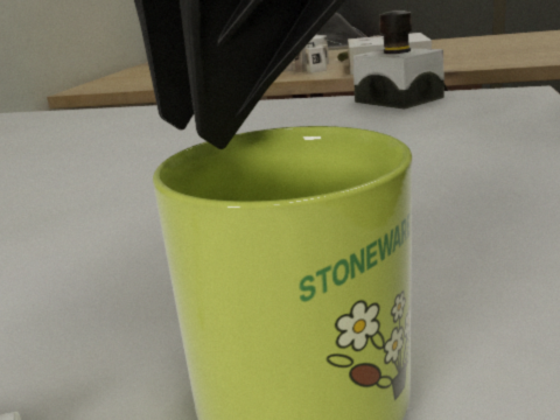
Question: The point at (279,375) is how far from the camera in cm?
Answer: 18 cm

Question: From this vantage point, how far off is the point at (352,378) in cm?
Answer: 18 cm

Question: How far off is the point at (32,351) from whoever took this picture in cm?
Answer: 27 cm

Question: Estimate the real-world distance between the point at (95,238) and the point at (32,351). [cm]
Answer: 13 cm

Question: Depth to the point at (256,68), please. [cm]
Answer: 21 cm

